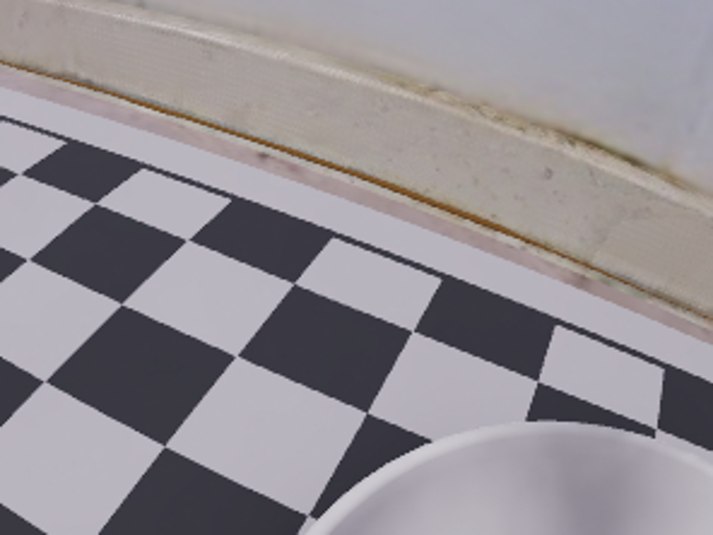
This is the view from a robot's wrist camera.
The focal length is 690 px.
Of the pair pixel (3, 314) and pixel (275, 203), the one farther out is pixel (275, 203).
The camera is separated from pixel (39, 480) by 0.164 meters.
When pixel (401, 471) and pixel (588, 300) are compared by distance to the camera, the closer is pixel (401, 471).
